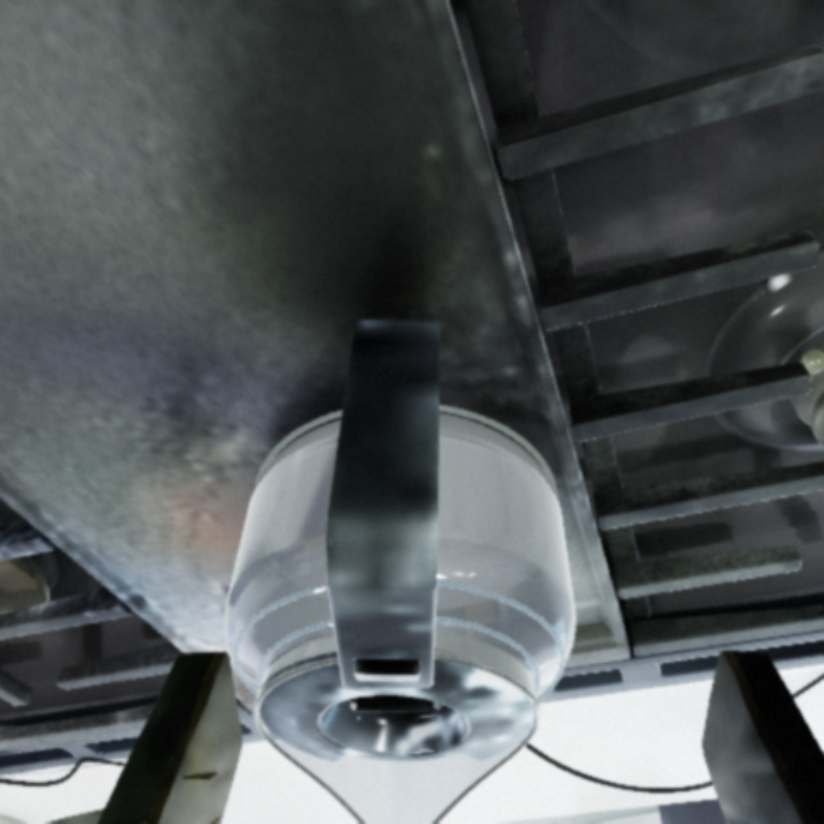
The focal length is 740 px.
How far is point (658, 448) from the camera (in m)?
0.389
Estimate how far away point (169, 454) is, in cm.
29.3
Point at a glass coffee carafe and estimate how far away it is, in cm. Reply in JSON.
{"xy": [454, 624], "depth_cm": 22.4}
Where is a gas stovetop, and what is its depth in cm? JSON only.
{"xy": [498, 43], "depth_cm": 20.0}
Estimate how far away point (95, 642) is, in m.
0.484
